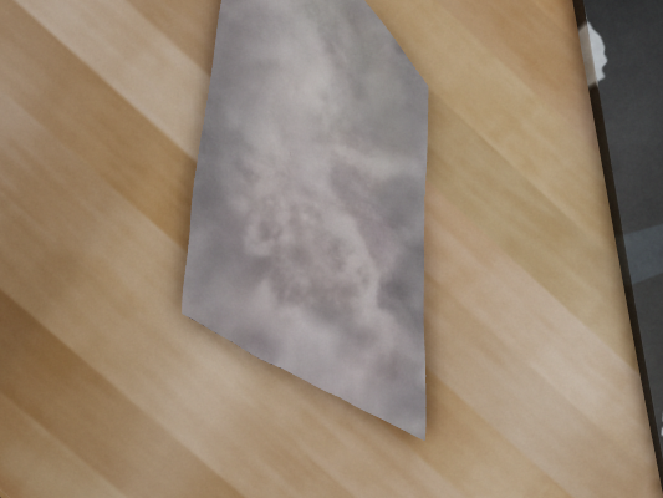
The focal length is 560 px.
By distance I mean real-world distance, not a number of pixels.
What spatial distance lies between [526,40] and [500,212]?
6.6cm

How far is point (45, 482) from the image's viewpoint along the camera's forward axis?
0.20 metres

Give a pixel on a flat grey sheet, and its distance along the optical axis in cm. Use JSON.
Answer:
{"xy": [321, 223], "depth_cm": 19.5}

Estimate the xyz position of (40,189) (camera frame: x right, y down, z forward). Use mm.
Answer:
(-101, -20, 203)

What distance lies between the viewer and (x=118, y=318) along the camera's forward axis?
20.2 centimetres

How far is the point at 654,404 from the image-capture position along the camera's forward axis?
19.9cm

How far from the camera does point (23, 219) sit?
0.20 meters

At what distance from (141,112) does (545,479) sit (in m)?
0.20

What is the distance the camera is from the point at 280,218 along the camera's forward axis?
19.3 centimetres

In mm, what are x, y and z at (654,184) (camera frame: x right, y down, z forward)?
(120, -24, 199)

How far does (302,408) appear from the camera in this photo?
0.20 m

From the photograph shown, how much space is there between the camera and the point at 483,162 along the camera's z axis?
206 millimetres

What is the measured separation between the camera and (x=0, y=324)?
20.2 centimetres

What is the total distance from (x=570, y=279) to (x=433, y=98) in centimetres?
8.5

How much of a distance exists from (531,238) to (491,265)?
0.02 meters
